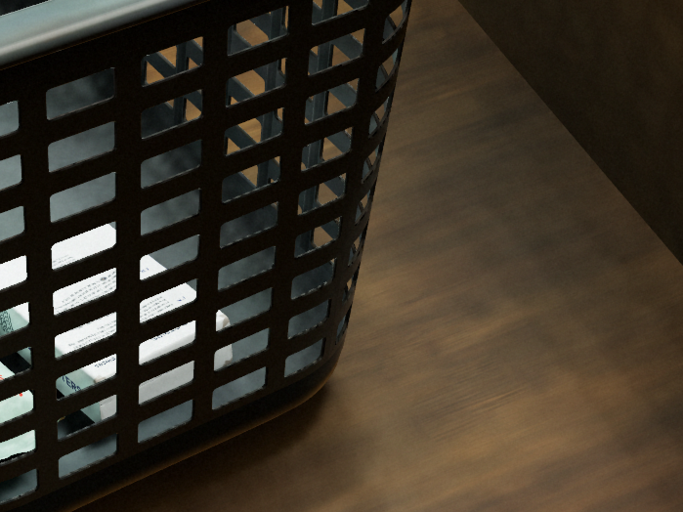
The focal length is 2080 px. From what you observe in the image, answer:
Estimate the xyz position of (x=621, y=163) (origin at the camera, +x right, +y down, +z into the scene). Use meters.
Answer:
(0.137, -0.045, 1.017)

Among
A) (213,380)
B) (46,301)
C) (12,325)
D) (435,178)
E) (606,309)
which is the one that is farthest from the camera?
(435,178)

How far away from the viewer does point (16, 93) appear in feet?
2.17

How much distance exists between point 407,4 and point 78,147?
0.28 m

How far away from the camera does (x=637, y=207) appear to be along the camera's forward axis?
1.01 m

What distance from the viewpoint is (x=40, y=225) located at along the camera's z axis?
704mm

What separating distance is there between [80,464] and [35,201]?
0.18 m

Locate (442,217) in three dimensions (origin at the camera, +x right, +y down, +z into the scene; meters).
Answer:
(0.049, -0.019, 1.006)

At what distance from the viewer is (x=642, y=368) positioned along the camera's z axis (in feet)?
3.04

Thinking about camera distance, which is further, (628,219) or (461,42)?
(461,42)

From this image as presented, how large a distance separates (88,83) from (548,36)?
235 millimetres

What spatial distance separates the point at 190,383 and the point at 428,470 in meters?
0.12

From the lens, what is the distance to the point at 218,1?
662 mm

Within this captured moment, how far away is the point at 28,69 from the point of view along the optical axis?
2.079 ft

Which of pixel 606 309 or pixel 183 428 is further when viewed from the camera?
pixel 606 309

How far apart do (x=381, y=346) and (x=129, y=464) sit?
15.7 cm

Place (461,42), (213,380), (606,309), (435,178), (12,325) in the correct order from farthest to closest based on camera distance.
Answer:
(461,42) > (435,178) > (606,309) > (12,325) > (213,380)

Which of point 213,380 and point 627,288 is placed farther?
point 627,288

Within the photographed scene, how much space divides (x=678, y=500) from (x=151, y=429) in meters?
0.22

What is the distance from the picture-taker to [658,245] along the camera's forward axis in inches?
39.10

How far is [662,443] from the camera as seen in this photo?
89.1cm

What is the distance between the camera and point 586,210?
1.01 meters

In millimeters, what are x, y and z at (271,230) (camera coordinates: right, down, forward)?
(-26, -10, 780)
